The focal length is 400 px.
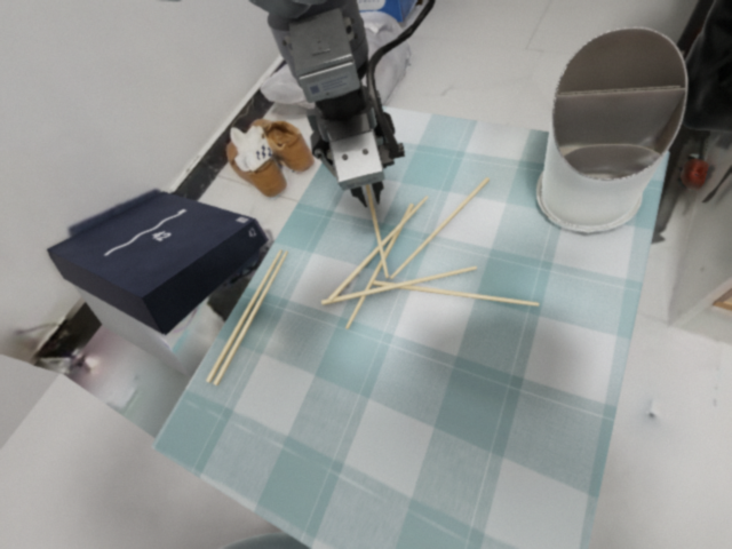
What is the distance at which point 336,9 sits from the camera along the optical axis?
0.307 meters

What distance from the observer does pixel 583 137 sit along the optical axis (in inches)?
17.76

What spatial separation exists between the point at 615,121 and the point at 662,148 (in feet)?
0.178

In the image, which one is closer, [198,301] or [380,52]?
[380,52]

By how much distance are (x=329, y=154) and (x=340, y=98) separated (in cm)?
7.0

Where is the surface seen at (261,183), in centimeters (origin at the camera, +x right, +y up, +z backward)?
(-30.8, 26.7, -118.8)

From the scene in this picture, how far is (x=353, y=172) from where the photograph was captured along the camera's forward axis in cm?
38.8

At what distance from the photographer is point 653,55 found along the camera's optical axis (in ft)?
1.299

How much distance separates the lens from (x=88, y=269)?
35.13 inches

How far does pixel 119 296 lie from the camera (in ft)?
2.811

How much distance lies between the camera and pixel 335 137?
39.5 cm

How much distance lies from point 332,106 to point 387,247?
208 millimetres

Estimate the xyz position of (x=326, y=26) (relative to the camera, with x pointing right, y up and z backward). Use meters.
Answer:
(-0.029, 0.184, -0.300)

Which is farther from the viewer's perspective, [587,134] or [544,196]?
[544,196]

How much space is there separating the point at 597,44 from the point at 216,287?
80.4 centimetres

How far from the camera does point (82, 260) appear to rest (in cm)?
92.4

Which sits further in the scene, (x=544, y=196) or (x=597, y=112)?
(x=544, y=196)
